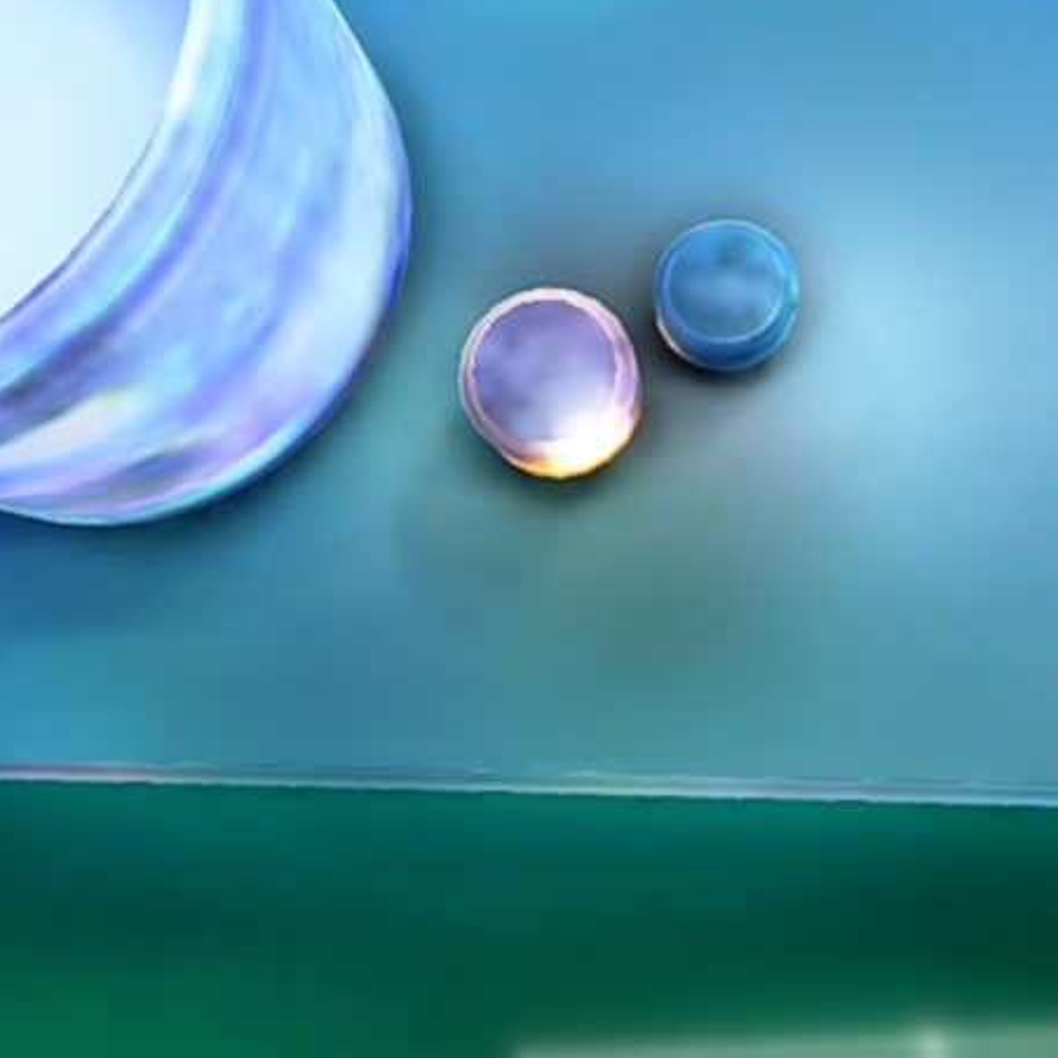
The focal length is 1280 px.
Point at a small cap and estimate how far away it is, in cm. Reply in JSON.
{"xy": [552, 402], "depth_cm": 21.9}
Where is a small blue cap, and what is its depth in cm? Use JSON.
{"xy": [735, 266], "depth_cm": 22.7}
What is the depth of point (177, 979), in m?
0.238
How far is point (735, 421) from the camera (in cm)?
23.8
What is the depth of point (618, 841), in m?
0.230
